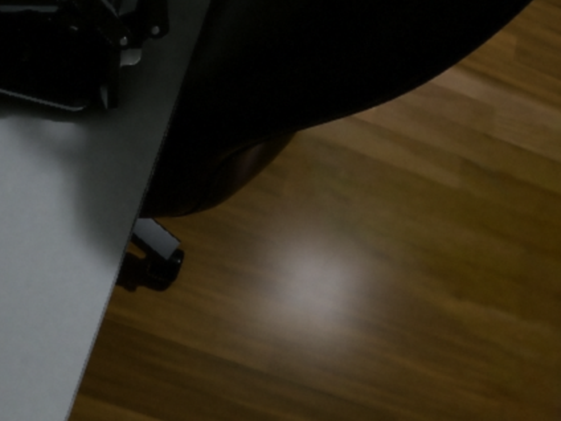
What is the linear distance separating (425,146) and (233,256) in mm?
421

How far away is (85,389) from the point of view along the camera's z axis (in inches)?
45.44

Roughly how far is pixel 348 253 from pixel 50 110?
0.909 metres

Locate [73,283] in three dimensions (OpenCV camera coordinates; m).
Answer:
(-0.114, 0.041, 0.454)

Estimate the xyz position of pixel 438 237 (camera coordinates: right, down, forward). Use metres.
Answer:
(0.269, 0.047, 1.415)

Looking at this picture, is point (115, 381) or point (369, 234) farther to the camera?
point (369, 234)

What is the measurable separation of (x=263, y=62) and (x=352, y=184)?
0.937 meters

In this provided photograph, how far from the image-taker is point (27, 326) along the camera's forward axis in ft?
1.438

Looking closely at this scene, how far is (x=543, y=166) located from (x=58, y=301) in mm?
1252

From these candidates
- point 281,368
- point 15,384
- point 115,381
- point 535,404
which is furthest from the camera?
point 535,404

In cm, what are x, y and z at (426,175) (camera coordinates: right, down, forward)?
(25.5, -6.1, 145.6)

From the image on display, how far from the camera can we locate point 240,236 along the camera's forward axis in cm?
131.1

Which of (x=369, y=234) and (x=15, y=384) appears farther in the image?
(x=369, y=234)

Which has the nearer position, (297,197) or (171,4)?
(171,4)

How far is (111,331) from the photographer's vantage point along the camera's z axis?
1.196 metres

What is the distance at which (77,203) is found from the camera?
1.549 ft

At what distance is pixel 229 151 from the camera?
0.548 metres

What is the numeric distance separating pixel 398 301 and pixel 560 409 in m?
0.320

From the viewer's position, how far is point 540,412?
1.346 meters

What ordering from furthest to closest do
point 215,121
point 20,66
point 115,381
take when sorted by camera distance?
point 115,381, point 215,121, point 20,66

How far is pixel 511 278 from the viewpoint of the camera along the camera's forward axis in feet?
4.679

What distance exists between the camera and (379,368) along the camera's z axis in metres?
1.294

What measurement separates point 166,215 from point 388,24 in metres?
0.293
